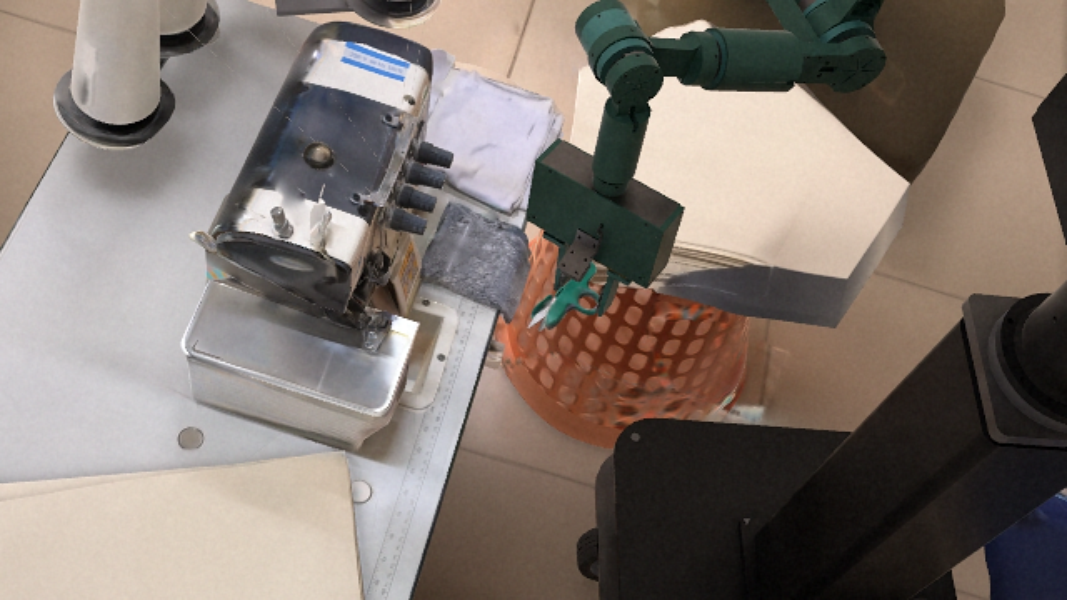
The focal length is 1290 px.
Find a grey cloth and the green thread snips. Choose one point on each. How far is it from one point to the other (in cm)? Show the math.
Grey cloth: pixel (485, 267), depth: about 147.6 cm
Green thread snips: pixel (564, 299), depth: about 139.2 cm
Offset across the image: about 9.5 cm
Depth offset = 147.6 - 139.2 = 8.4 cm
Distance = sqrt(offset across the image^2 + depth offset^2) = sqrt(9.5^2 + 8.4^2) = 12.7 cm
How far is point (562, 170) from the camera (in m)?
1.272
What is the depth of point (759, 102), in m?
1.926
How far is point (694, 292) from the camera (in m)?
1.820
